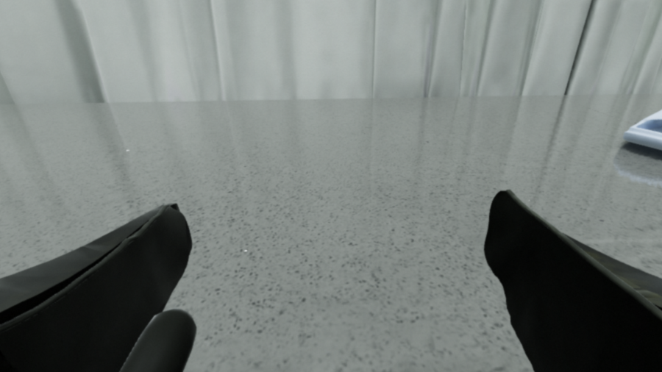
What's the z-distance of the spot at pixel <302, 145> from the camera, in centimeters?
46.1 cm
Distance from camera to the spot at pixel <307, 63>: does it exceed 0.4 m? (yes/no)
Yes
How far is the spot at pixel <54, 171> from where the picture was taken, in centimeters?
40.0 cm
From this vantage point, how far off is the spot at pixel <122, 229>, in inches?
3.5 in
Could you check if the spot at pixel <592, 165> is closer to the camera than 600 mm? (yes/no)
Yes
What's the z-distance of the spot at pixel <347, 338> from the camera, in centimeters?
18.7 cm
